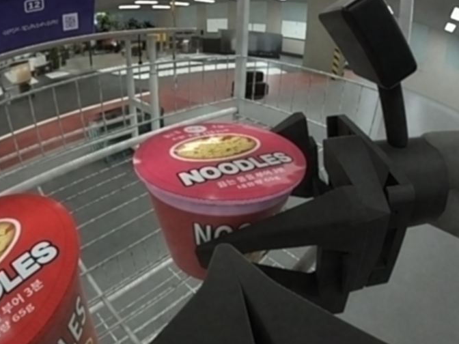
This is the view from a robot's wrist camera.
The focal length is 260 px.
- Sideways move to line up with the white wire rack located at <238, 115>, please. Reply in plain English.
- 0.061 m to the right to line up with the white wire rack located at <238, 115>.
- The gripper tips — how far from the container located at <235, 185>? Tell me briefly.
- Roughly 0.035 m.
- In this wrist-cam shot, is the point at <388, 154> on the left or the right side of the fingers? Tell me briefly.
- Right, that's it.
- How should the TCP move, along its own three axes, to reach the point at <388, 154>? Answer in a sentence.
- The fingertips will meet the point at <388, 154> after a gripper-frame move of 0.093 m to the right, 0.029 m up and 0.040 m forward.
